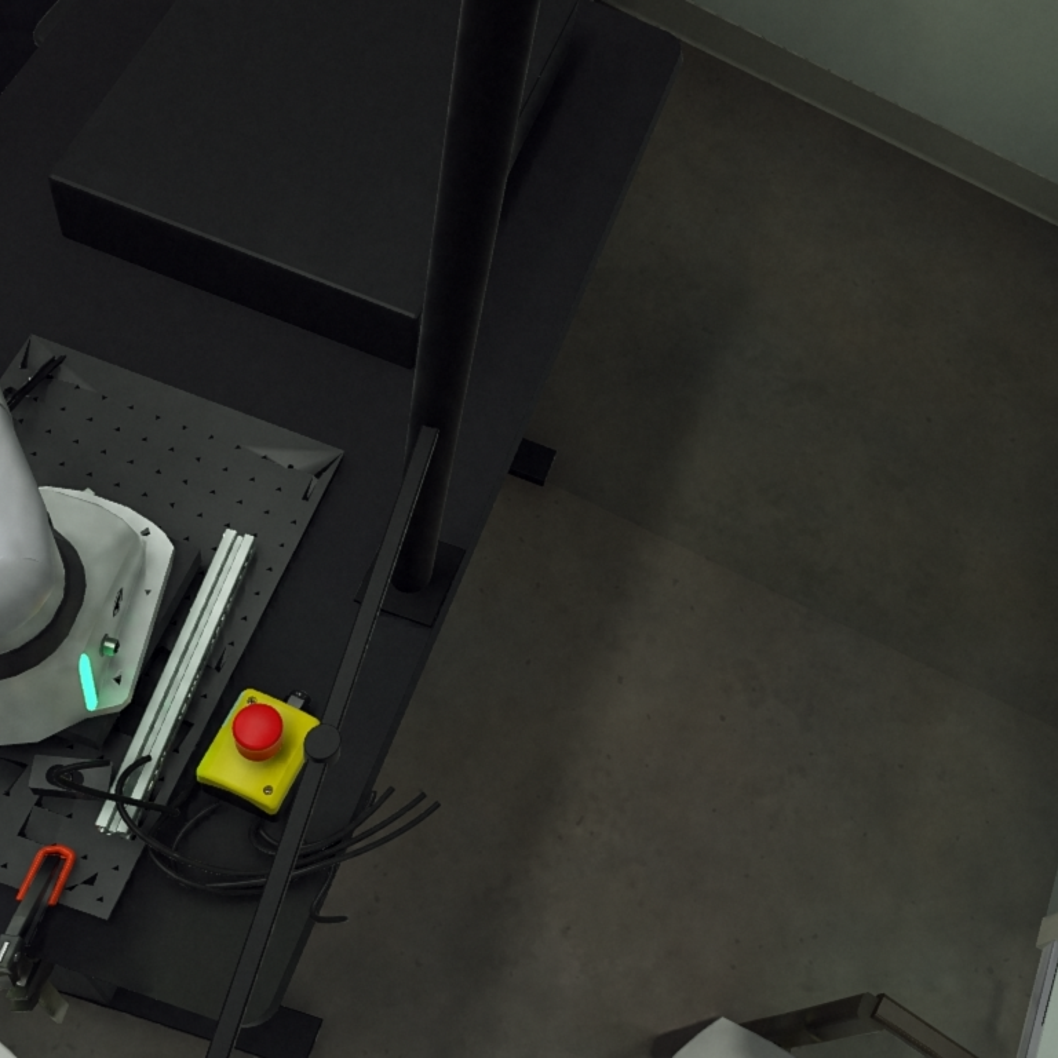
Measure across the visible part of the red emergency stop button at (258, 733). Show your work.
Real size ≈ 4.7 cm
Opposite edges: (252, 704), (264, 760)
Apparent size = √((264 - 252)² + (760 - 704)²) = 57 px
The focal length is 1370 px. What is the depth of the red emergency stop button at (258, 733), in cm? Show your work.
Distance from the camera = focal length × real size / apparent size = 1370 × 4.7 / 57 = 113.0 cm
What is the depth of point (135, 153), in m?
1.28
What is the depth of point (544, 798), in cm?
204.1
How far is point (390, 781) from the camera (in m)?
2.00
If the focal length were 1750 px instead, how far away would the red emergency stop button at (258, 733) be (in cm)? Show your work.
Distance from the camera = focal length × real size / apparent size = 1750 × 4.7 / 57 = 144.3 cm
